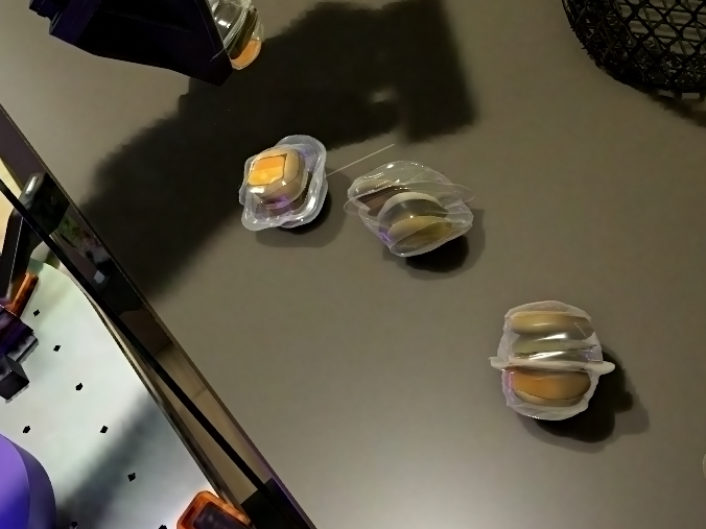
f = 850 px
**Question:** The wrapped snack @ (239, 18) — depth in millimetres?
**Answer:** Around 400 millimeters.

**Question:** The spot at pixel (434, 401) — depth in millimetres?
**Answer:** Around 304 millimeters.

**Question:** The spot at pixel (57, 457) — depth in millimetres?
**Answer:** Around 485 millimeters.

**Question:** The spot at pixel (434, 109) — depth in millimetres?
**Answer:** Around 390 millimeters.

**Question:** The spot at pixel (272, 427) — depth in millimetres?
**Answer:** Around 321 millimeters.

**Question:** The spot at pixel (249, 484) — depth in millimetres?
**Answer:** Around 1369 millimeters.

